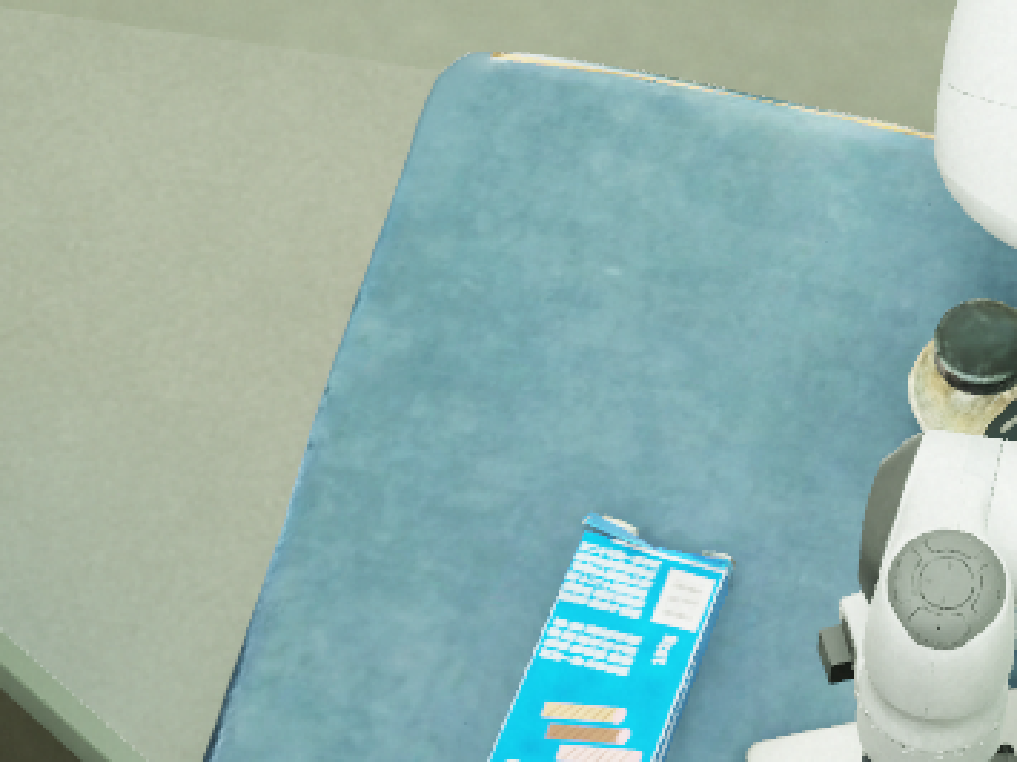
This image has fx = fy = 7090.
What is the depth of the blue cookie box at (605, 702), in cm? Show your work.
Physical size ~ 10.3 cm
Edge pixels: (524, 672), (675, 728)
Apparent size = sqrt((675 - 524)**2 + (728 - 672)**2) = 161 px
Distance from the camera = focal length * physical size / apparent size = 7090 * 10.3 / 161 = 453.6 cm
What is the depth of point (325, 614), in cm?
459.3
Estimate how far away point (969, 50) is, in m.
4.059
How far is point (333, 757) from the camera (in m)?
4.544
